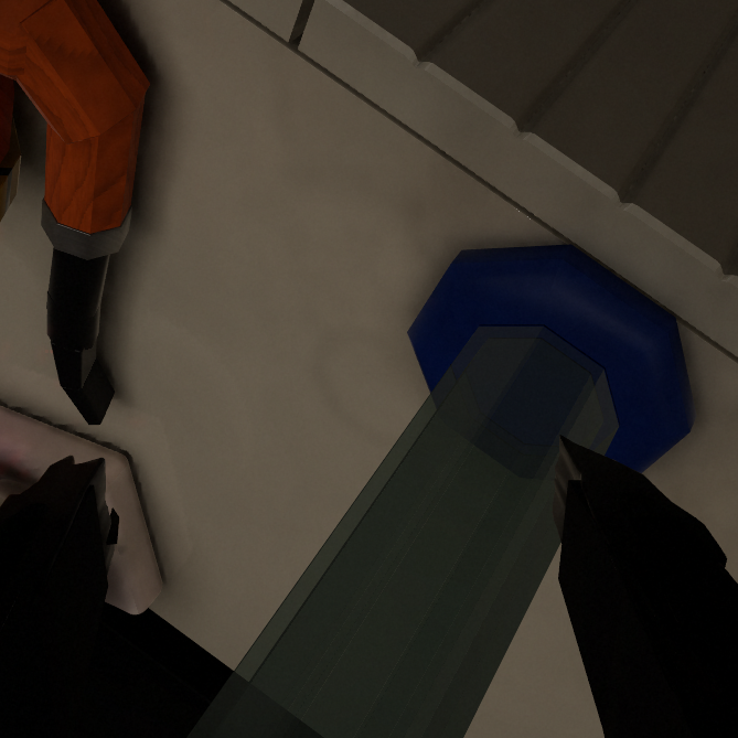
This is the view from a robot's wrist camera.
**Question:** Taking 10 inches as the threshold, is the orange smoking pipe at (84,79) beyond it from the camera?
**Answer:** no

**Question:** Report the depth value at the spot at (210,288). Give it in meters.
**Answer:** 0.279 meters

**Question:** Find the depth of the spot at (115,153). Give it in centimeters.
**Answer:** 23.7 centimeters

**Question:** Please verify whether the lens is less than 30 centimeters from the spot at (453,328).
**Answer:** yes

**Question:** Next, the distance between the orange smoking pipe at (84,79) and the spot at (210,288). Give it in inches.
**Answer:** 2.9 inches

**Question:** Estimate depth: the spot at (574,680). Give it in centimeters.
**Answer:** 31.1 centimeters

